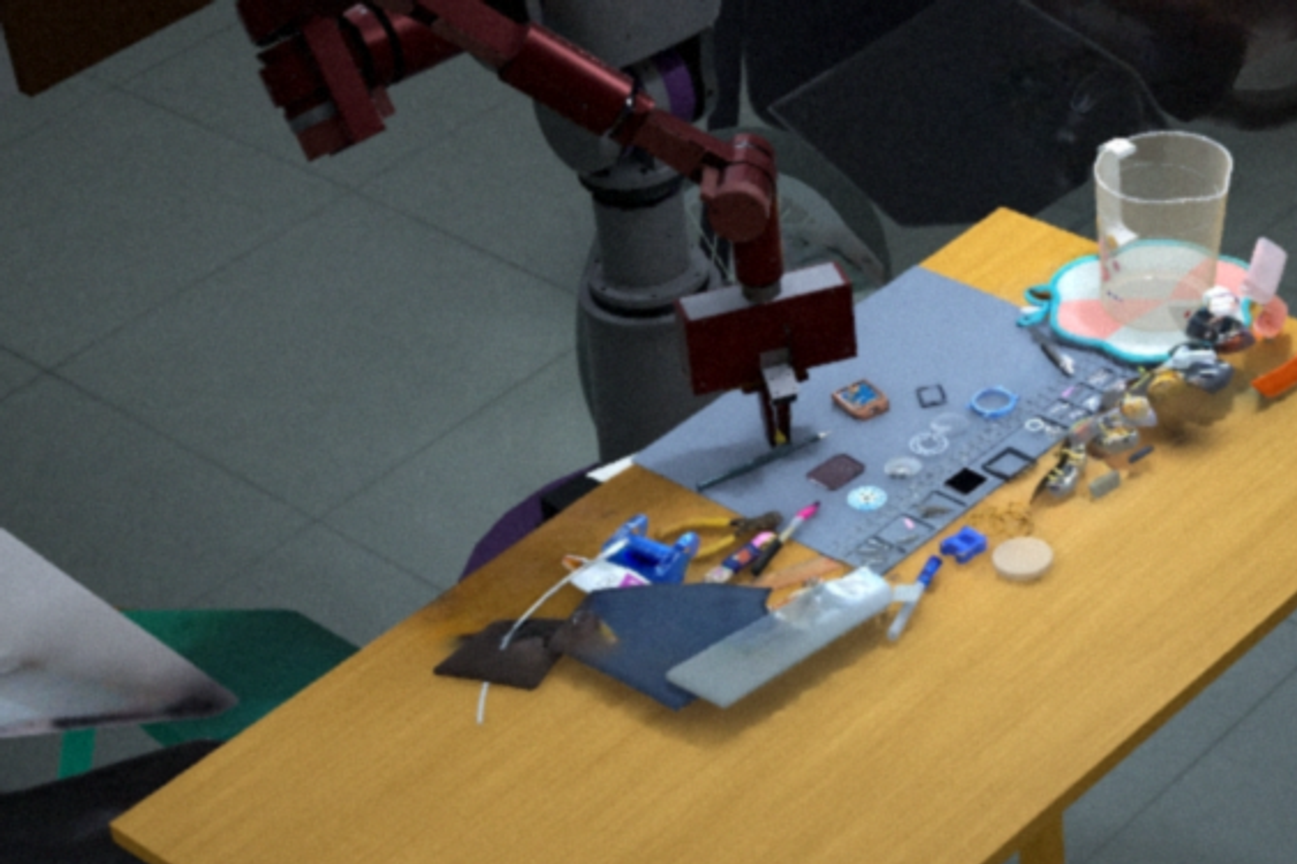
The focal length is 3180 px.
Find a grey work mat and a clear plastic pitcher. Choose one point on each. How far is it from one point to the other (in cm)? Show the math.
Grey work mat: at (911, 349), depth ≈ 315.4 cm
Clear plastic pitcher: at (1166, 183), depth ≈ 314.4 cm
Offset across the image ≈ 30.0 cm
Depth offset = 315.4 − 314.4 = 1.0 cm
Total distance = √(offset across the image² + depth offset²) = √(30.0² + 1.0²) = 30.0 cm
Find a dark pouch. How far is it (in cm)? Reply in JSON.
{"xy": [528, 671], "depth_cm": 279.9}
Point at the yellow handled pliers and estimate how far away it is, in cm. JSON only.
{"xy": [756, 524], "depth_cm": 293.2}
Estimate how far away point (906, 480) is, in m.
2.980
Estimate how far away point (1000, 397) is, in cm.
307.3
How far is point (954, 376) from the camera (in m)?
3.109
